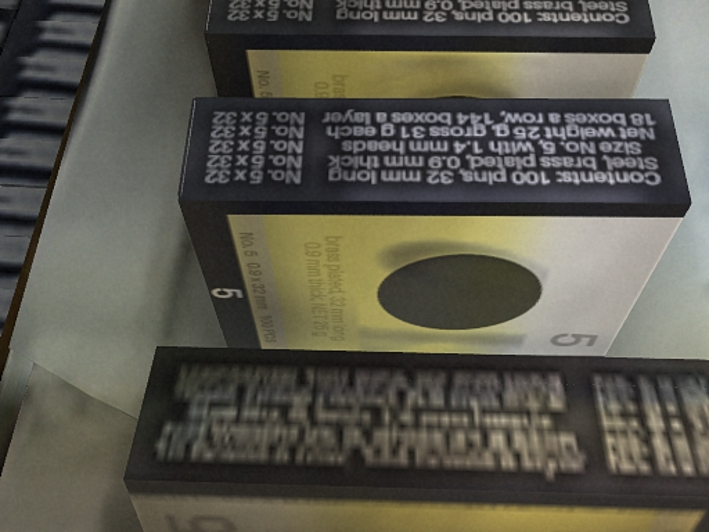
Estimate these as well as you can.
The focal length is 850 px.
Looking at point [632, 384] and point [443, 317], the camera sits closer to point [632, 384].
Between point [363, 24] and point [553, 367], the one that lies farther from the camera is point [363, 24].
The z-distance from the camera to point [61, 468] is 14.4 centimetres.
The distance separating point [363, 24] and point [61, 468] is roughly 8.9 centimetres.
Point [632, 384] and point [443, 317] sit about 4.5 centimetres from each other.
